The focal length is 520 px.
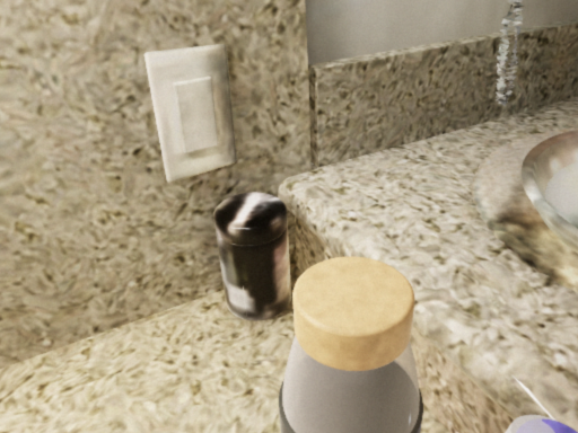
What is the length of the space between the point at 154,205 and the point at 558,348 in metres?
0.356

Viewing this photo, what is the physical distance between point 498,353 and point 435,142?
336mm

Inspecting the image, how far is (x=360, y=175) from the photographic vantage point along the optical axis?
0.549 meters

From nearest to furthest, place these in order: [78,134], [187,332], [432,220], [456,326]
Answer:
[456,326], [78,134], [432,220], [187,332]

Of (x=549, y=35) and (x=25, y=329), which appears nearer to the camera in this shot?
(x=25, y=329)

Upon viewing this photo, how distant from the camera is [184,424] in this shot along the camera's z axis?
0.432 meters

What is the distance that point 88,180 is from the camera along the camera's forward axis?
17.82 inches

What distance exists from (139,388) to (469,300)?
0.296 m

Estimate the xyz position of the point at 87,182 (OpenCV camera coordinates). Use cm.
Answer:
(-17.5, -3.0, 45.3)

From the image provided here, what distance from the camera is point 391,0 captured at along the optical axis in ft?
1.761

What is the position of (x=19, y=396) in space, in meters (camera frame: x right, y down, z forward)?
(-0.240, 0.161, 0.465)

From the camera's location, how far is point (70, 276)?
48.5 cm

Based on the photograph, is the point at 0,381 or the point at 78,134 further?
the point at 0,381

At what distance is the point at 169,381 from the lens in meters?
0.471

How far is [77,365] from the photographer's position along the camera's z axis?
1.617 ft

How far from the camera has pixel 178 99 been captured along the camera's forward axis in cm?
44.5

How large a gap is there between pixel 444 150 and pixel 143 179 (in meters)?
0.336

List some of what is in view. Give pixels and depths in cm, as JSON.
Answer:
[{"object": "black tin", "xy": [244, 217], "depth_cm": 48.7}]
